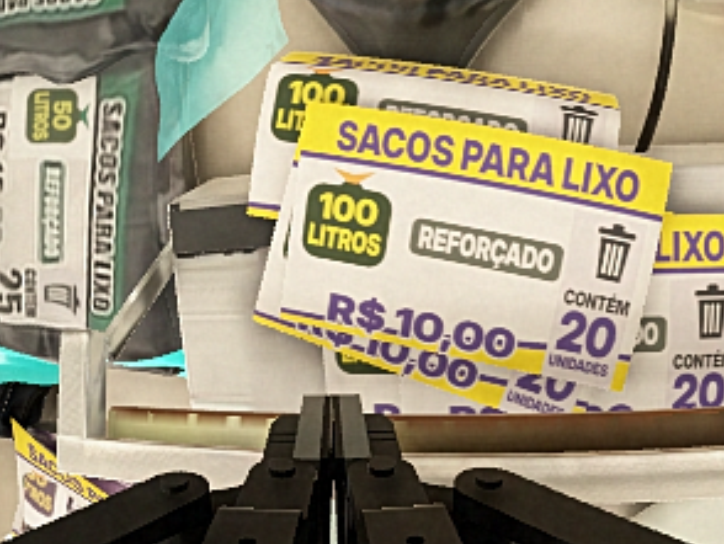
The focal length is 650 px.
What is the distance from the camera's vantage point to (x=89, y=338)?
23.8 cm

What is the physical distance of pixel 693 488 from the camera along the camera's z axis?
0.175 m

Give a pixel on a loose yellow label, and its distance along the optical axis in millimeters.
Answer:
(405,215), 254 millimeters

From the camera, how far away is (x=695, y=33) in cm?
27.6

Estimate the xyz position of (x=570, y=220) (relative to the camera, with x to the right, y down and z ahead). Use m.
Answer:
(0.079, -0.020, 0.239)

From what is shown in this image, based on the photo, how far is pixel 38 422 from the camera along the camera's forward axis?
383mm

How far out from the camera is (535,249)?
244 mm

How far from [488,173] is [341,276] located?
0.073 m

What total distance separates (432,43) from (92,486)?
310 millimetres

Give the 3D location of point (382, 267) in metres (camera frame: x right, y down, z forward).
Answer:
(0.008, -0.002, 0.259)

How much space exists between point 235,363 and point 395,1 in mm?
179

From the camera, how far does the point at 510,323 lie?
25.1cm

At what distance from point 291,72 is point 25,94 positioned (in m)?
0.163

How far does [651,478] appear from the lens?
17.9 cm

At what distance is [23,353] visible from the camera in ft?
1.121
